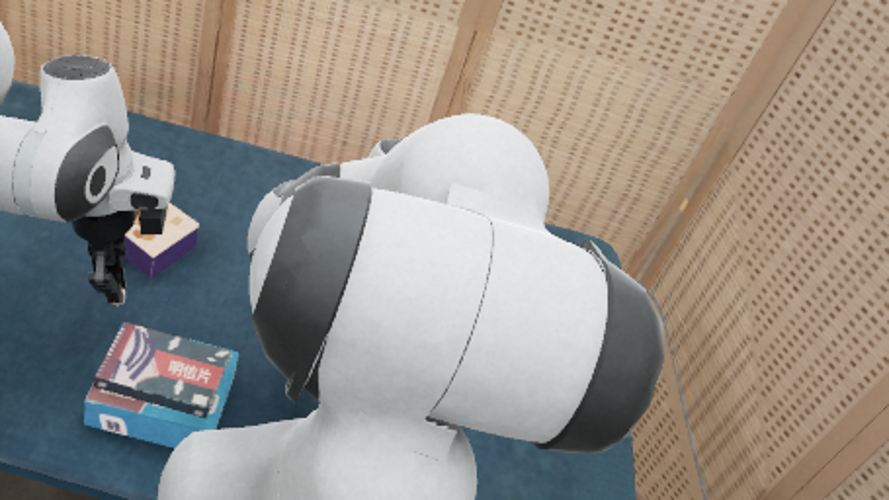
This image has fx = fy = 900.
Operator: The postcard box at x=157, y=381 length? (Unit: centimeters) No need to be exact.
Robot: 14
